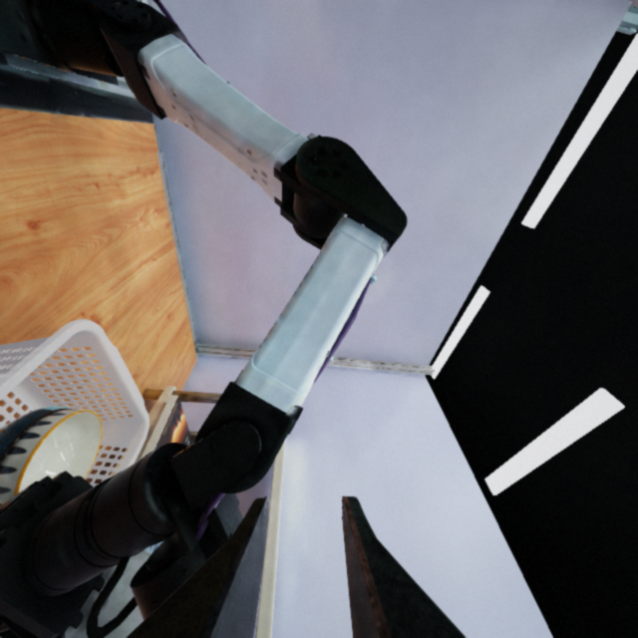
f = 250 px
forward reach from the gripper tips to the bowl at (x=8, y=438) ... 5.3 inches
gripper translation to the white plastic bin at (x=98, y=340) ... 10.1 inches to the left / 3.6 inches up / 6.7 inches forward
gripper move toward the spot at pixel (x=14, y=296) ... 14.1 inches to the left / 5.7 inches up / 6.5 inches forward
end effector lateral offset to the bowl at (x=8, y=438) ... 12.0 inches to the left
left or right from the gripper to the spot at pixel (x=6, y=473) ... left
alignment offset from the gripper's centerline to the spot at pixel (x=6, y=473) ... 11.5 inches to the left / 1.4 inches down
